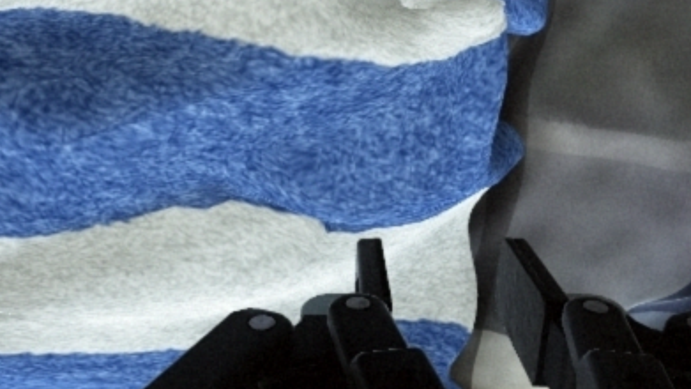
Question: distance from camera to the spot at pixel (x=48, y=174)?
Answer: 0.170 m

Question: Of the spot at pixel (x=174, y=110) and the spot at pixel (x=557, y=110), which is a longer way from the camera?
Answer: the spot at pixel (x=557, y=110)

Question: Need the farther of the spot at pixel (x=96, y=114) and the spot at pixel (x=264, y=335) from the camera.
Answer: the spot at pixel (x=96, y=114)

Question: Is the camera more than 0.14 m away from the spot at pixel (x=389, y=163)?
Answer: yes

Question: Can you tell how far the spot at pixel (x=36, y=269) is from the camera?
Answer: 0.178 m

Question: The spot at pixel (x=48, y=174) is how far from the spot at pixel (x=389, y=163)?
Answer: 0.093 m

